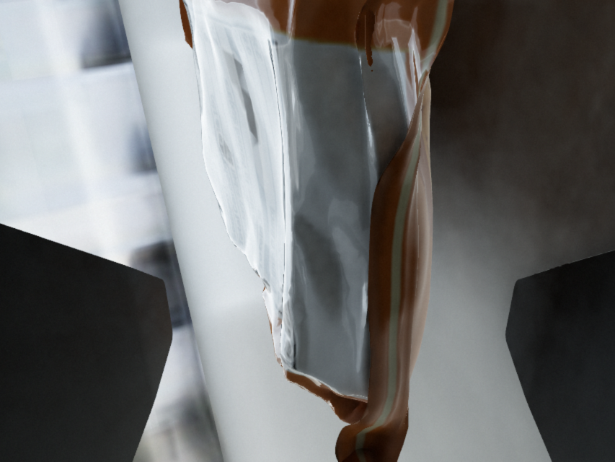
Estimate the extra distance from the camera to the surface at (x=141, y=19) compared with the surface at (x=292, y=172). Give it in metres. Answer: The surface at (x=141, y=19) sits 0.310 meters further back.
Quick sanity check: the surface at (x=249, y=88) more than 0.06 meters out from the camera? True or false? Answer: true
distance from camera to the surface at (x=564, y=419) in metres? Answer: About 0.080 meters from the camera.
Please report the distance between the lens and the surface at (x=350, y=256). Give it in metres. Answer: I'd say 0.092 meters.
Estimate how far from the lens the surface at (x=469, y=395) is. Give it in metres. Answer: 0.144 meters.
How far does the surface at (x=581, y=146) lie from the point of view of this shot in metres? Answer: About 0.096 meters from the camera.
